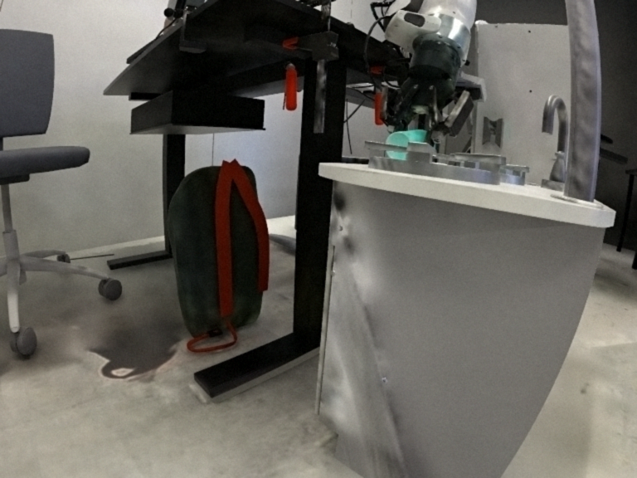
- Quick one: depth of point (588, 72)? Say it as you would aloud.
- Sixteen centimetres
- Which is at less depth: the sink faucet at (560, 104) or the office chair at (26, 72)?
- The sink faucet
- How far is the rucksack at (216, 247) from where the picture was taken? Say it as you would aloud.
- Seventy-two centimetres
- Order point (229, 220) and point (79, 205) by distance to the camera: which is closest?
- Point (229, 220)
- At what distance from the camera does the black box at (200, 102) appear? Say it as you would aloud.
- Seventy-nine centimetres
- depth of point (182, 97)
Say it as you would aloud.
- Seventy-five centimetres
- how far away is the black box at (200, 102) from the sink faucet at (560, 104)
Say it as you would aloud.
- Eighty-two centimetres
